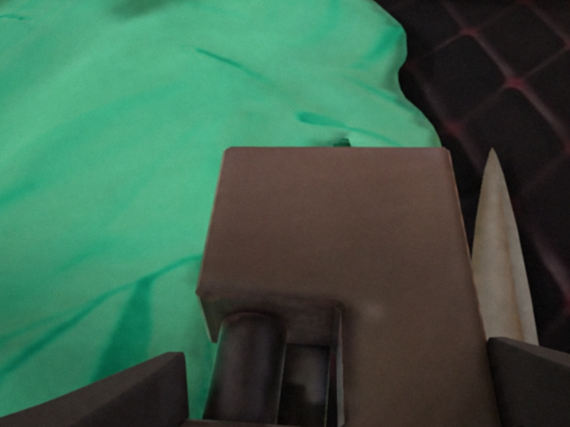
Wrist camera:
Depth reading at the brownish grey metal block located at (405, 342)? The distance from the camera to the brownish grey metal block located at (405, 342) is 0.085 meters.
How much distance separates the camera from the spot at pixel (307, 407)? The depth of the spot at pixel (307, 407) is 0.095 meters.
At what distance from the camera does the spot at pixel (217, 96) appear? The camera's distance to the spot at pixel (217, 96) comes out to 0.232 meters.
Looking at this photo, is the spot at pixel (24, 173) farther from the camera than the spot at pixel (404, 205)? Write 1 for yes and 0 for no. 1
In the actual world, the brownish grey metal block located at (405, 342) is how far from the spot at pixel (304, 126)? In the real scene, the brownish grey metal block located at (405, 342) and the spot at pixel (304, 126) are separated by 0.145 meters, point to point.
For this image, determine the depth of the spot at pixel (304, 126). The distance between the lens and the spot at pixel (304, 126) is 0.219 meters.
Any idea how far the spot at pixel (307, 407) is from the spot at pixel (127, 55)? The spot at pixel (127, 55) lies at a distance from the spot at pixel (307, 407) of about 0.208 meters.
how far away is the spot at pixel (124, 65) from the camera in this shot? From the lens, the spot at pixel (124, 65) is about 0.251 meters away.
